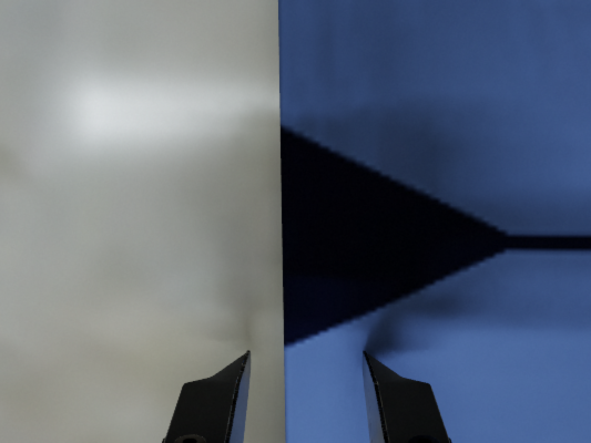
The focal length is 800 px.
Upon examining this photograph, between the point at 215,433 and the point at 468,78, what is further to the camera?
the point at 468,78

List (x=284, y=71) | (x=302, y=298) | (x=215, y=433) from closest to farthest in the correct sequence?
(x=215, y=433)
(x=284, y=71)
(x=302, y=298)

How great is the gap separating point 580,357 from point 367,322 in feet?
0.181

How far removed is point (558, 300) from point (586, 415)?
0.118 ft

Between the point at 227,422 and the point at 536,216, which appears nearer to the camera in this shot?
the point at 227,422

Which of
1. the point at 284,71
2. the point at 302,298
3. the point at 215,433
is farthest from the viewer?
the point at 302,298

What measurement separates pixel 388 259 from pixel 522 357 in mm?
45

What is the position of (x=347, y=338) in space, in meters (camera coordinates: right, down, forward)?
(0.013, 0.029, 0.199)

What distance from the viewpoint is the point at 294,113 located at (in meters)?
0.178

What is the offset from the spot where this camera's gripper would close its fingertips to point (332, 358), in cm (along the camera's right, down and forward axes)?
(0.6, 0.0, 0.0)

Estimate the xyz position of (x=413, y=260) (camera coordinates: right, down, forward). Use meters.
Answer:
(0.028, 0.009, 0.191)

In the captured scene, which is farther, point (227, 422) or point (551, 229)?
point (551, 229)

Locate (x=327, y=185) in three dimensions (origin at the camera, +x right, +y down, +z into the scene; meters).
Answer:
(0.007, -0.008, 0.184)

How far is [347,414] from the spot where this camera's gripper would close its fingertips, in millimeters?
20

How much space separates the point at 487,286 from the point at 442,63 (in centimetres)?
5.6

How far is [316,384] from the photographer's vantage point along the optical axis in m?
0.205

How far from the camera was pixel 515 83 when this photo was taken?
174mm

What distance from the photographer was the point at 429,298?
19.5 centimetres

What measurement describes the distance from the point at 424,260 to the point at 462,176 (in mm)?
23

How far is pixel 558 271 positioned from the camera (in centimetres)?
19.2

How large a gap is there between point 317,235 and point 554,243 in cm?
5.7

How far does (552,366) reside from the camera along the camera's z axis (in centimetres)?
20.2

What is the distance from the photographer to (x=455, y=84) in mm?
175

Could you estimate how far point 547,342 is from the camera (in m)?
0.200

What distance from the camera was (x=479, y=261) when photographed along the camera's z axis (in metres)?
0.192
